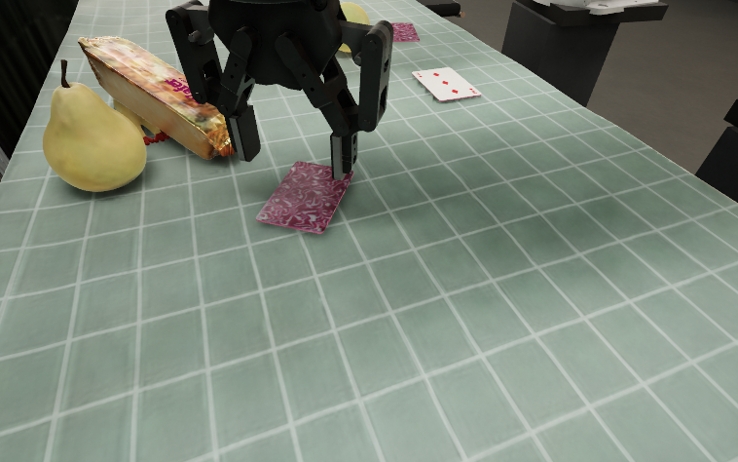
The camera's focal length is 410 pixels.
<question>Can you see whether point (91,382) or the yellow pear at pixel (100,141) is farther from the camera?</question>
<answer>yellow pear at pixel (100,141)</answer>
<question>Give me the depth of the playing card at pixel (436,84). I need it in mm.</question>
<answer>512</answer>
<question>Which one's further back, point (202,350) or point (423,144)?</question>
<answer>point (423,144)</answer>
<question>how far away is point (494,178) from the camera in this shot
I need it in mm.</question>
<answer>371</answer>
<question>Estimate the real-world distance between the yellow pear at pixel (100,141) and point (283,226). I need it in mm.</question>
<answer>154</answer>
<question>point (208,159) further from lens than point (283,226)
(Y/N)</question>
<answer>Y</answer>
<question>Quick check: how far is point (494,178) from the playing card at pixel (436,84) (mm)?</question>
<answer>198</answer>
